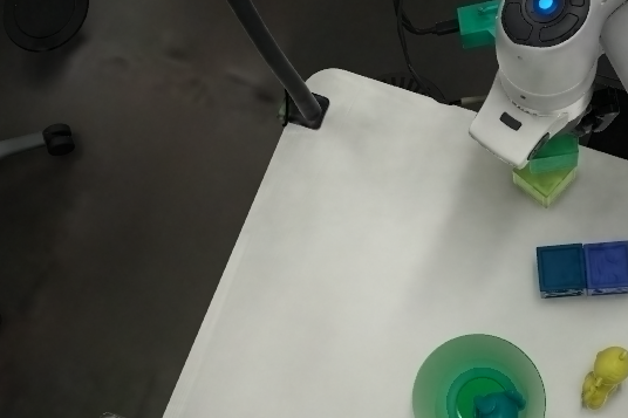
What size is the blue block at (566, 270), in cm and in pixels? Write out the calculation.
Real size ≈ 5.4 cm
Edges: (537, 273), (584, 269)
Apparent size = √((584 − 537)² + (273 − 269)²) = 47 px
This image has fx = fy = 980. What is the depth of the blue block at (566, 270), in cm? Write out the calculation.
Distance = focal length × real size ÷ apparent size = 980 × 5.4 ÷ 47 = 112.6 cm
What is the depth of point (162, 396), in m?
1.931
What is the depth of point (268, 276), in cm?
128.7
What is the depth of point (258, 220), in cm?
130.6
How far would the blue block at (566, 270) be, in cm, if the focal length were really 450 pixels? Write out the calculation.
Distance = focal length × real size ÷ apparent size = 450 × 5.4 ÷ 47 = 51.7 cm
